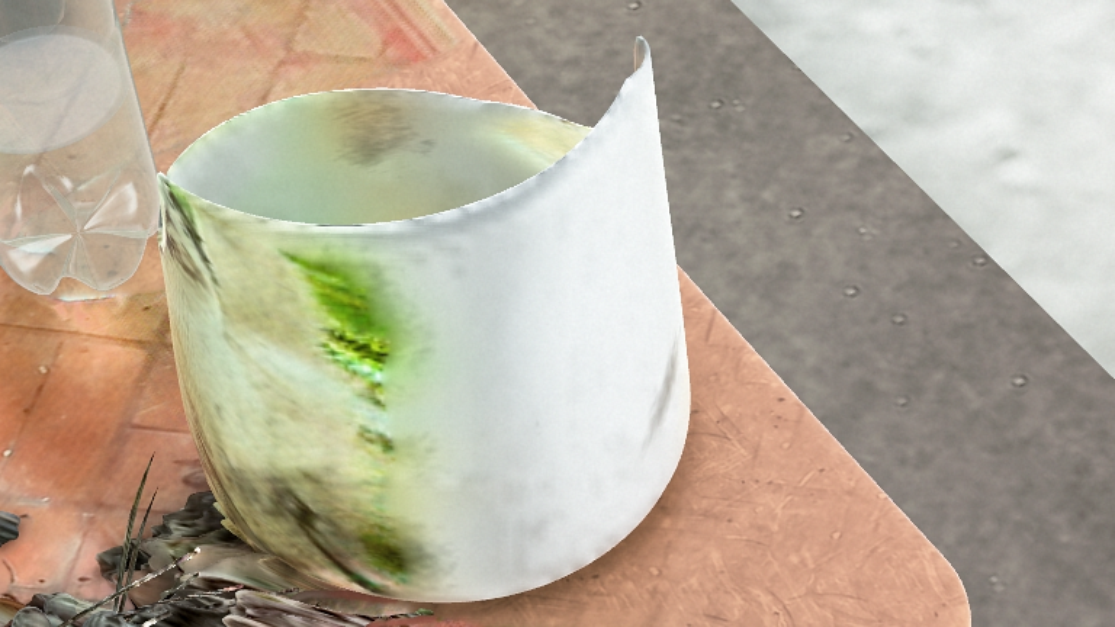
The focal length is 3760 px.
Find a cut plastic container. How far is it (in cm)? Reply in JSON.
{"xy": [382, 272], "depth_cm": 140.6}
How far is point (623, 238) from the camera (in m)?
1.451
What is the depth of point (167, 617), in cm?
153.9
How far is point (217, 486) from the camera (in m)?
1.565
